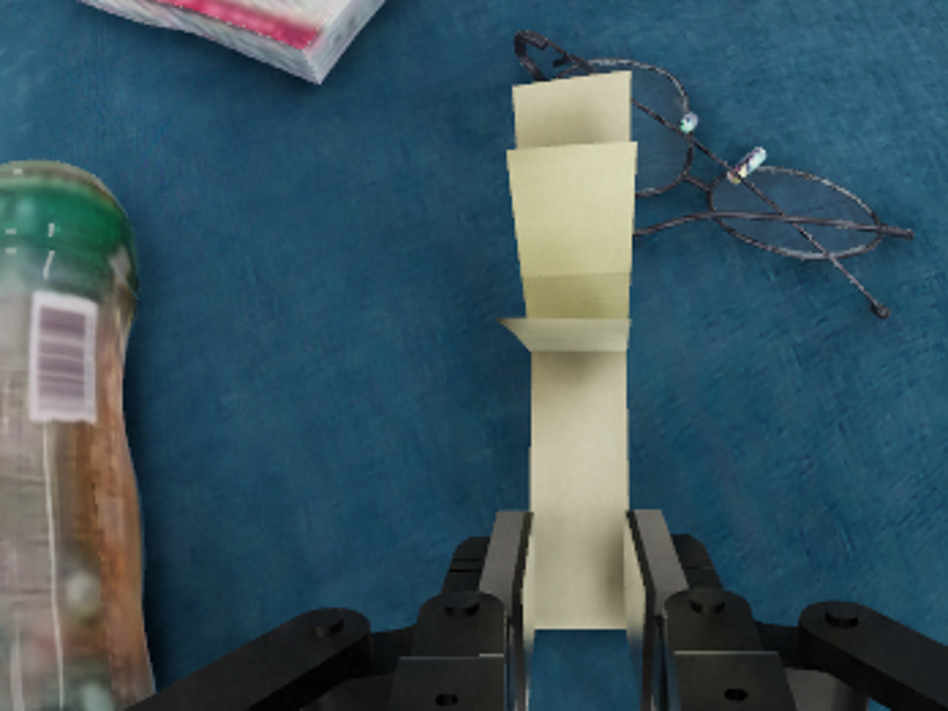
1. What is the remaining forward travel for the fingers to reach the eyeglasses located at (818, 205)?
a: 8 inches b: 4 inches c: 30 inches d: 15 inches
b
2. Is the arm lined up on the eyeglasses located at (818, 205), give or take 2 inches?
a: No b: Yes
a
